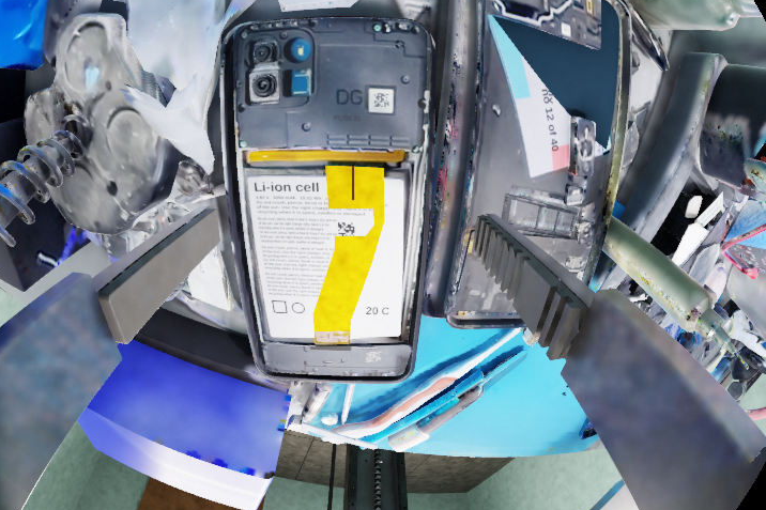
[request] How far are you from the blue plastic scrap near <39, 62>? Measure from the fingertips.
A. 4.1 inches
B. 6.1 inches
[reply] B
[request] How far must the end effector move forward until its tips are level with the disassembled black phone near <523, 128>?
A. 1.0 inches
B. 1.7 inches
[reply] A
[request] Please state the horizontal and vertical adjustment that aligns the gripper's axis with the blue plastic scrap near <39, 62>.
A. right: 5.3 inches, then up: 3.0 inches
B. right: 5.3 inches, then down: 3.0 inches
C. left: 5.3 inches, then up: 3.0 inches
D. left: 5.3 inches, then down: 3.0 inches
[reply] C
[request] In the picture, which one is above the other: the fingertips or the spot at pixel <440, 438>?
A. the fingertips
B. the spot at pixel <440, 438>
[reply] A
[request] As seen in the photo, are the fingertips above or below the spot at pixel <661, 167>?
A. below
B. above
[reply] A
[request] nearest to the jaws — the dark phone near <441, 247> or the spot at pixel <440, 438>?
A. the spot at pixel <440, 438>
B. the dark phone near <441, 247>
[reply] B
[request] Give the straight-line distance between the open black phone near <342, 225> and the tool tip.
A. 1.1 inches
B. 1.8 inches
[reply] A
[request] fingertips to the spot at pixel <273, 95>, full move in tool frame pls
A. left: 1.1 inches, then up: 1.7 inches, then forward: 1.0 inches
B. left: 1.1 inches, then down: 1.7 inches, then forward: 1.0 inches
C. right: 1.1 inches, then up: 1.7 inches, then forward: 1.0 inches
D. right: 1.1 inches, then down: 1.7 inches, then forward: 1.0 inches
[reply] A
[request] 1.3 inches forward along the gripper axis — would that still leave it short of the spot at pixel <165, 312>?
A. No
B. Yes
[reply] B
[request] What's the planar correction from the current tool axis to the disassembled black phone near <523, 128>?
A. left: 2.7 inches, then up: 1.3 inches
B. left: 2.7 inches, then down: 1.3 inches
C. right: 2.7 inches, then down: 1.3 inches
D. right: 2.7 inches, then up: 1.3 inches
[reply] D
